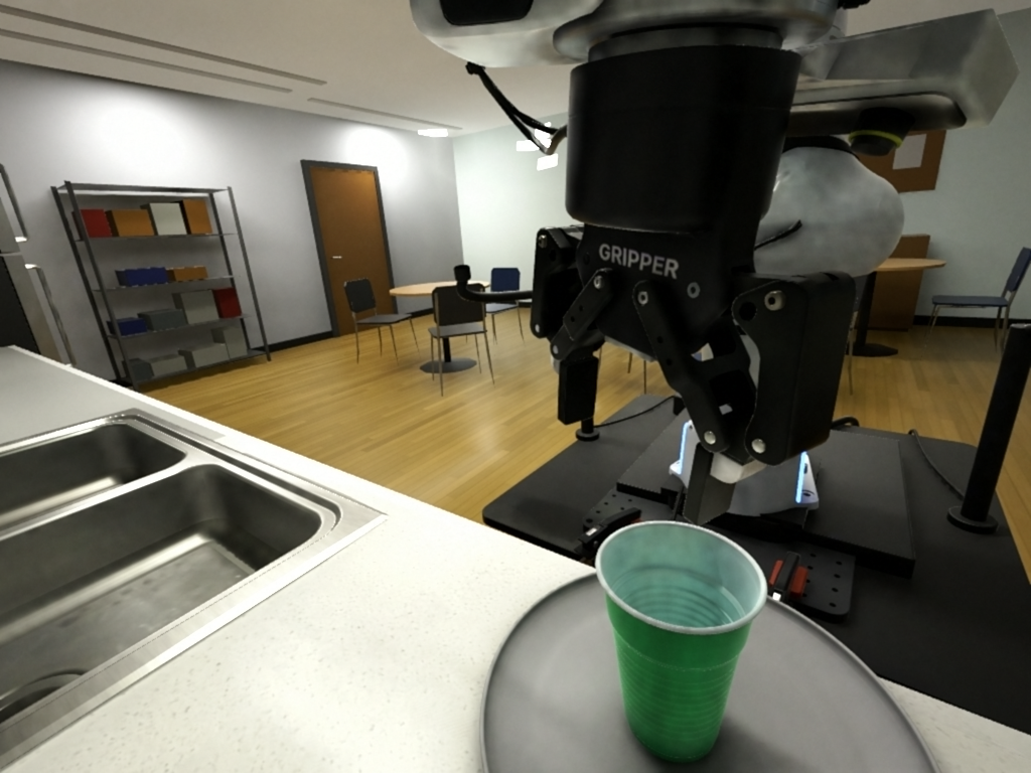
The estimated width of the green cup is 8 centimetres.
